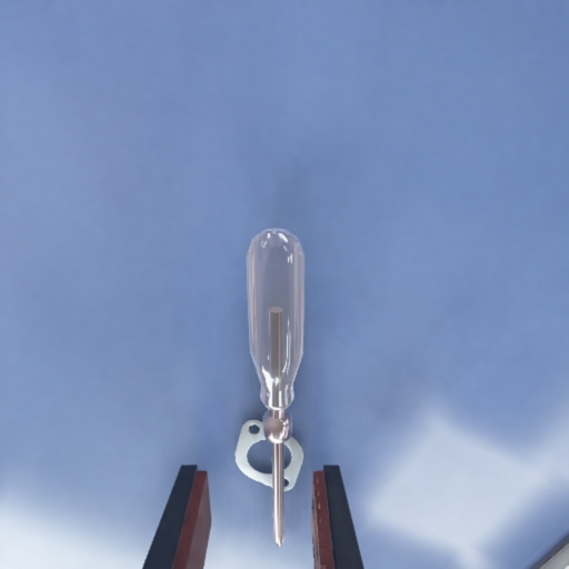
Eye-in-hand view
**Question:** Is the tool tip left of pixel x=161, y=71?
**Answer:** No

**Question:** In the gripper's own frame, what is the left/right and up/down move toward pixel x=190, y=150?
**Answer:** 1.5 cm to the left / 9.7 cm up

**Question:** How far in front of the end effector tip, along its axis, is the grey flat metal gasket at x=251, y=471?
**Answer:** 1.1 cm

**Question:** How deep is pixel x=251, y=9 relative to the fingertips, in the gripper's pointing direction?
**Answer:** 1.2 cm

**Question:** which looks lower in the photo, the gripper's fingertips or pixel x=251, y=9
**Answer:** The gripper's fingertips

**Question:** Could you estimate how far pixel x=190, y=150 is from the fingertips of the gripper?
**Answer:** 9.9 cm

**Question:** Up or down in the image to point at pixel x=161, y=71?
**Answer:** Up

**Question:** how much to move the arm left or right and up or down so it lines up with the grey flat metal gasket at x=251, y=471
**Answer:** 0.3 cm to the left / 0.1 cm up

